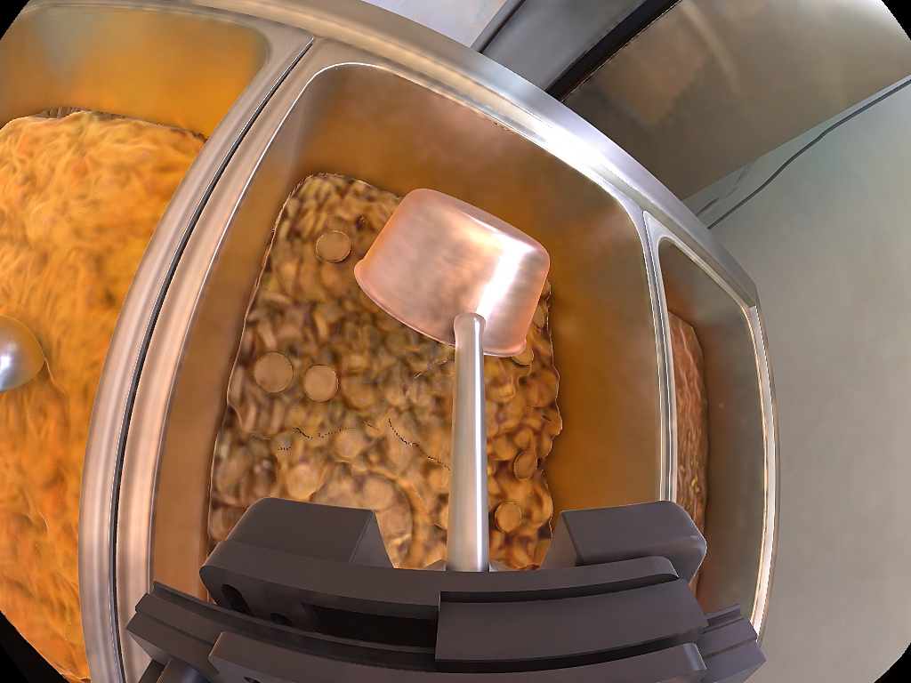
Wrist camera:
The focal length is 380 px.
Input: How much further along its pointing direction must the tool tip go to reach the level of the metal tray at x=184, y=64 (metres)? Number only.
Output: 0.120
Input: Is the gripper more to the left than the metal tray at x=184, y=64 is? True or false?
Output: False.
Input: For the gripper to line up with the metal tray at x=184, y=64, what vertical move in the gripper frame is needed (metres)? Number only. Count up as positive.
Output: 0.289
